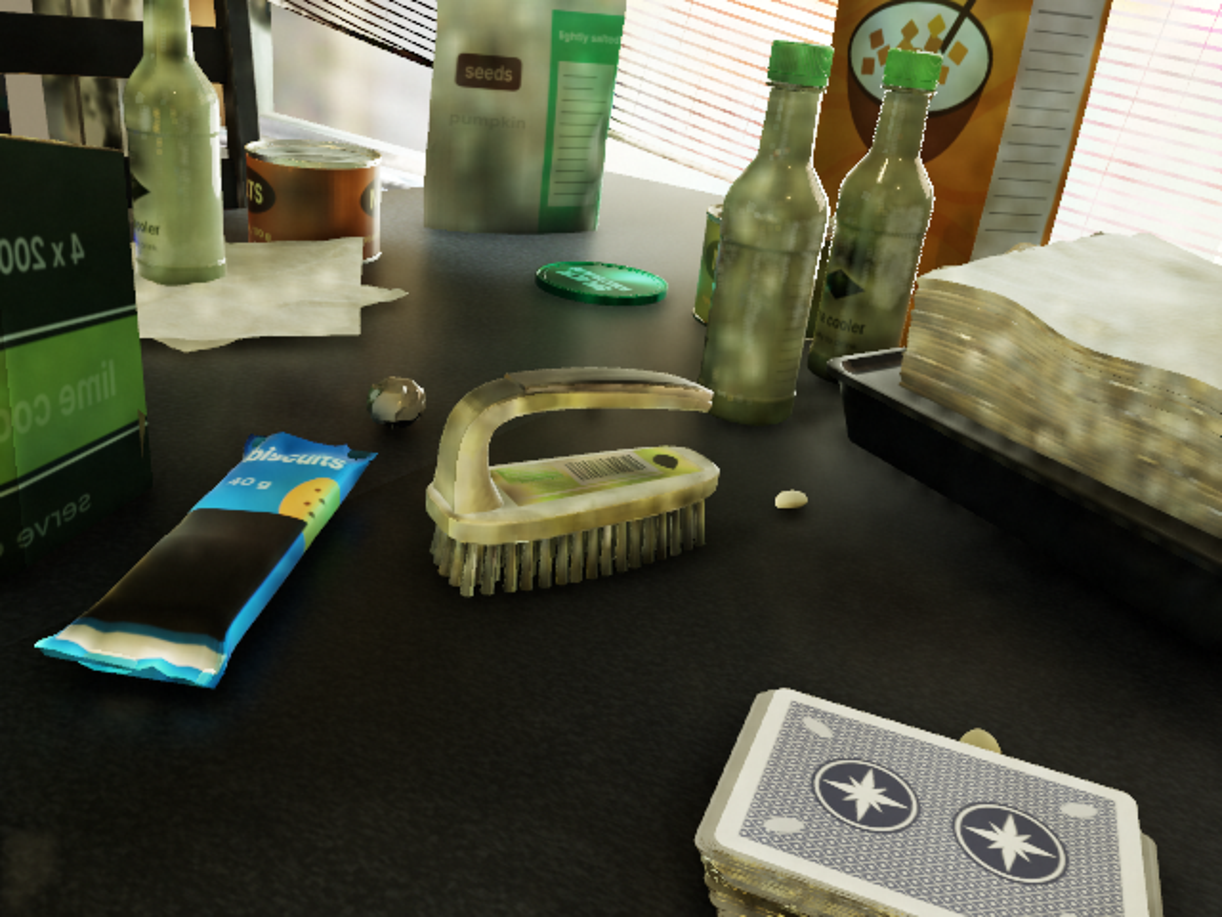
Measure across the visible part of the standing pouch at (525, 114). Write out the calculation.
Real size ≈ 14.0 cm
Edge pixels: (429, 107), (610, 121)
Size in the image = √((610 − 429)² + (121 − 107)²) = 182 px
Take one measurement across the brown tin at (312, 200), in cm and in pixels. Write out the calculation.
Real size ≈ 8.0 cm
Edge pixels: (248, 199), (379, 202)
Size in the image = √((379 − 248)² + (202 − 199)²) = 131 px
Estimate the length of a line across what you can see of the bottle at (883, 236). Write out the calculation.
Real size ≈ 4.4 cm
Edge pixels: (834, 227), (921, 244)
Size in the image = √((921 − 834)² + (244 − 227)²) = 89 px
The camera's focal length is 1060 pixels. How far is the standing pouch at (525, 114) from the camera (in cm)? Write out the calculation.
Depth = focal length × real size ÷ size in the image = 1060 × 14.0 ÷ 182 = 81.5 cm
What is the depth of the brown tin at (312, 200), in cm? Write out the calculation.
Depth = focal length × real size ÷ size in the image = 1060 × 8.0 ÷ 131 = 64.7 cm
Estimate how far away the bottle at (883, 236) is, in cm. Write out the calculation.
Depth = focal length × real size ÷ size in the image = 1060 × 4.4 ÷ 89 = 52.4 cm
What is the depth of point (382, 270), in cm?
67.8
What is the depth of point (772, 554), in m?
0.38
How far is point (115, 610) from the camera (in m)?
0.28
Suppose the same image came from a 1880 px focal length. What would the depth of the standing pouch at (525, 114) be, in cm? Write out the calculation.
Depth = focal length × real size ÷ size in the image = 1880 × 14.0 ÷ 182 = 144.6 cm
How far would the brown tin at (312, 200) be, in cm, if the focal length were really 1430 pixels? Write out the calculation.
Depth = focal length × real size ÷ size in the image = 1430 × 8.0 ÷ 131 = 87.3 cm
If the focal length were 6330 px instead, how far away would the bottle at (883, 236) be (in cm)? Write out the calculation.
Depth = focal length × real size ÷ size in the image = 6330 × 4.4 ÷ 89 = 312.9 cm
